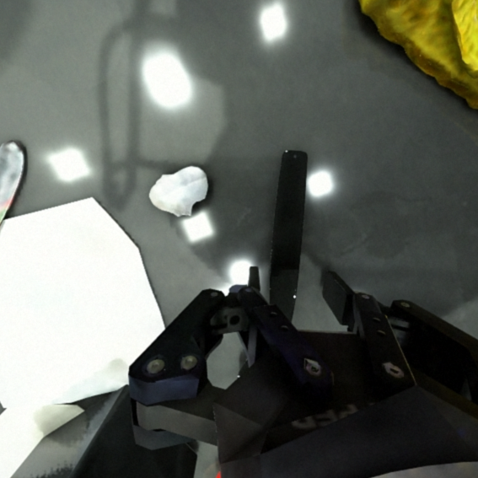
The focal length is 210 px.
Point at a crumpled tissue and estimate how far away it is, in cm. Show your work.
Pixel: (171, 187)
Opposite edges: (165, 210), (197, 167)
Size in pixels = √((197 - 165)² + (210 - 167)²) = 54 px
Real size ≈ 3.8 cm
Distance = focal length · real size / size in pixels = 210 · 3.8 / 54 = 14.8 cm
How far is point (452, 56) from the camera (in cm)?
13.2
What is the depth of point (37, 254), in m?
0.161
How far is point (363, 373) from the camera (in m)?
0.073
